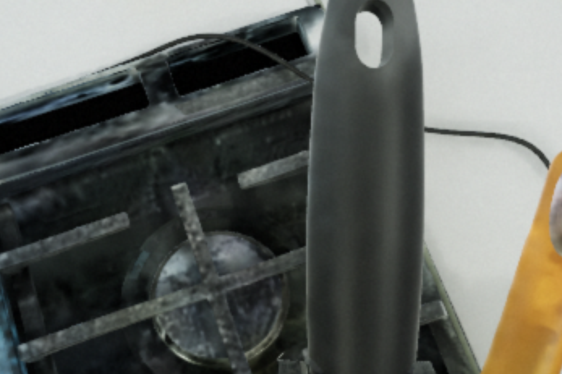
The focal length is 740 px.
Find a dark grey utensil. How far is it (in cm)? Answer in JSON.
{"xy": [373, 106], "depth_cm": 14.6}
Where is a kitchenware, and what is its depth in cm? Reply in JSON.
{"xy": [549, 272], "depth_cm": 28.7}
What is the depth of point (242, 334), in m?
0.488
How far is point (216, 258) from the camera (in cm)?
50.3
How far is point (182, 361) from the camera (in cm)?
49.3
